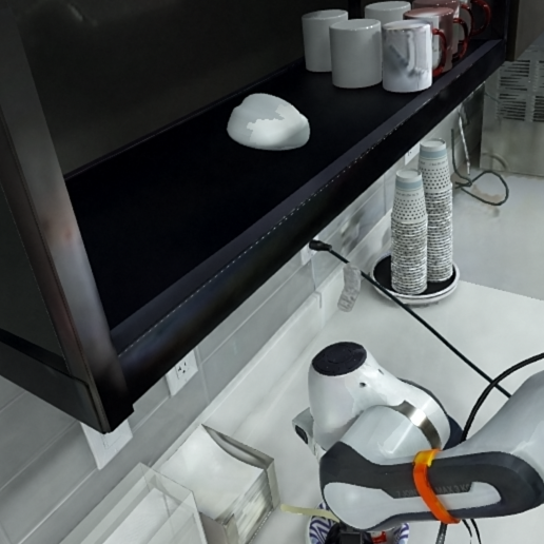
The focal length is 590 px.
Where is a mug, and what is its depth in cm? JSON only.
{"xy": [414, 41], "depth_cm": 86.7}
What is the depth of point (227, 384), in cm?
116.5
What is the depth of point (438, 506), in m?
0.555
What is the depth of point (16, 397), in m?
0.755
